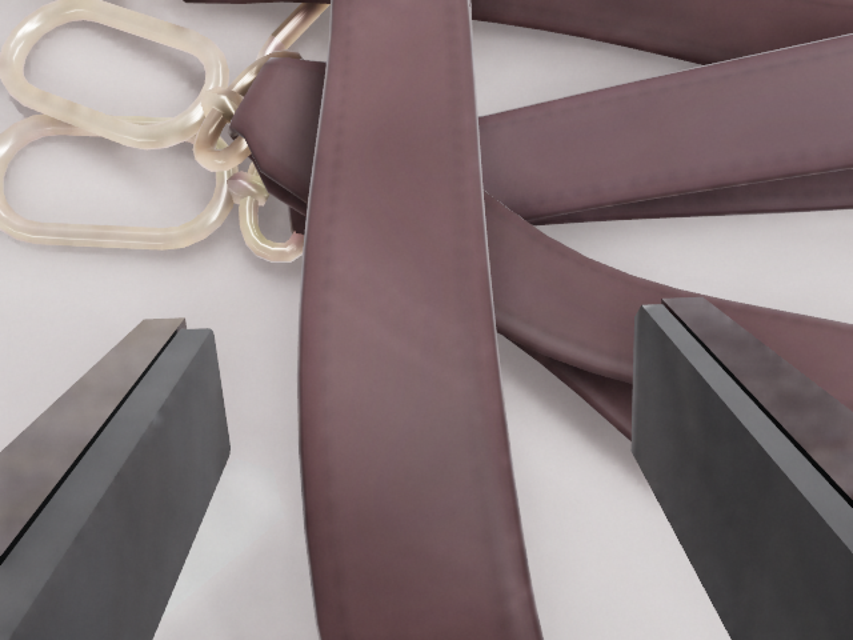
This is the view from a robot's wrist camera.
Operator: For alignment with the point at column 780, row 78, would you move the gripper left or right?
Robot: right
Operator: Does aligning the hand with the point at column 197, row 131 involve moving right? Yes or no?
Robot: no
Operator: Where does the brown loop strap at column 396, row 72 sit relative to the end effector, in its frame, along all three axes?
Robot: left by 0.3 cm / up by 2.8 cm / forward by 3.3 cm
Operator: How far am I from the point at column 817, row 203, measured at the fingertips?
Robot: 9.7 cm
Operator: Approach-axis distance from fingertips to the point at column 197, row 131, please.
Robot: 5.7 cm
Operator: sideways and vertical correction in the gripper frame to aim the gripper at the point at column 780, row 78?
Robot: right by 5.4 cm / up by 2.7 cm
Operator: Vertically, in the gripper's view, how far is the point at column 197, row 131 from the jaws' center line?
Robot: up by 1.8 cm
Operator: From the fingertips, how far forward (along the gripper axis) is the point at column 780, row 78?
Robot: 4.8 cm
